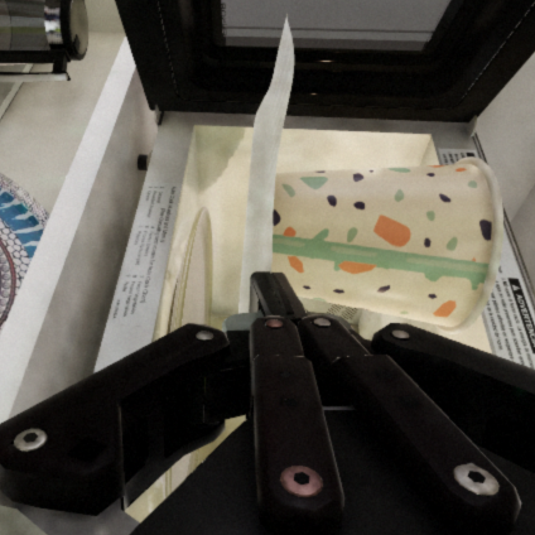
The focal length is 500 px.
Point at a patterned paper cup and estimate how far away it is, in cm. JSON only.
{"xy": [326, 244], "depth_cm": 23.6}
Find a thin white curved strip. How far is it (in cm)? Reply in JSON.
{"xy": [256, 226], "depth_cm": 19.8}
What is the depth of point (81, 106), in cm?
102.5
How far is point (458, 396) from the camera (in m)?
0.119
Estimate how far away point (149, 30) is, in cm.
32.9
